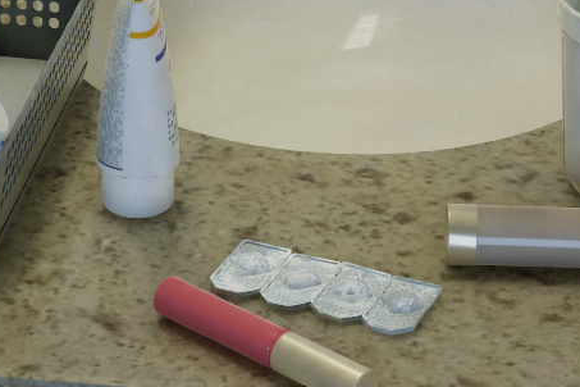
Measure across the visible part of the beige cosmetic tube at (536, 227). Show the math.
Real size ~ 2.7 cm
Edge pixels: (535, 266), (537, 206)
Size in pixels = sqrt((537 - 535)**2 + (266 - 206)**2) = 60 px
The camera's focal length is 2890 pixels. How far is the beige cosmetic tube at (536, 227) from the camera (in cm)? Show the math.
Depth = focal length * real size / size in pixels = 2890 * 2.7 / 60 = 130.1 cm
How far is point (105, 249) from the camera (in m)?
1.33
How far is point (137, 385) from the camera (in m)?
1.22
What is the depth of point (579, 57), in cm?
134.4
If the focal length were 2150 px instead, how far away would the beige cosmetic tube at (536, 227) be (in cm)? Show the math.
Depth = focal length * real size / size in pixels = 2150 * 2.7 / 60 = 96.8 cm
